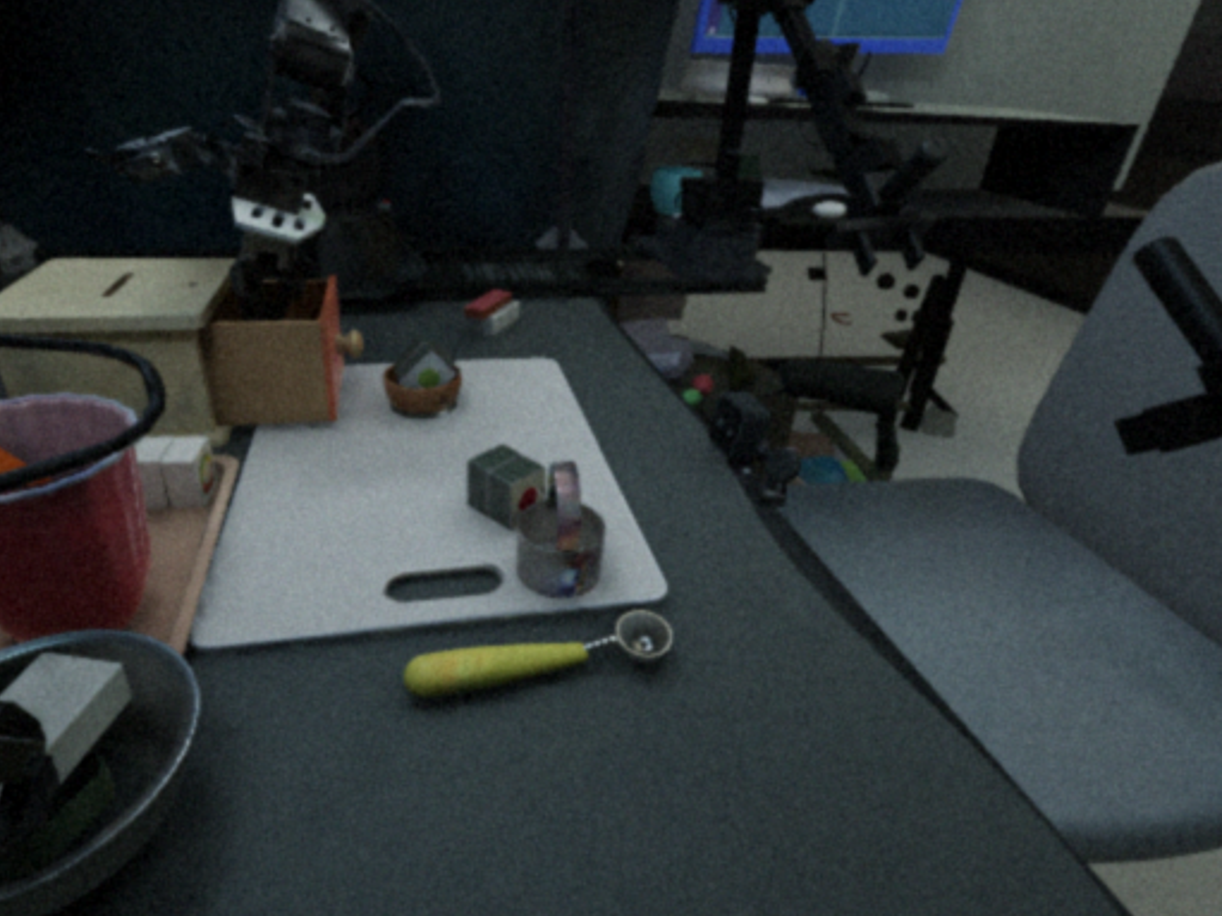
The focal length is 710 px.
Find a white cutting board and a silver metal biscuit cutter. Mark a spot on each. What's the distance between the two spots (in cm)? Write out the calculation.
White cutting board: at (273, 587), depth ≈ 41.9 cm
Silver metal biscuit cutter: at (575, 563), depth ≈ 41.1 cm
Offset across the image ≈ 17.9 cm
Depth offset = 41.9 - 41.1 = 0.8 cm
Total distance = sqrt(offset across the image^2 + depth offset^2) = sqrt(17.9^2 + 0.8^2) = 17.9 cm
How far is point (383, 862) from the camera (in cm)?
29.1
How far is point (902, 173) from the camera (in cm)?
62.8
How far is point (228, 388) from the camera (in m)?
0.56
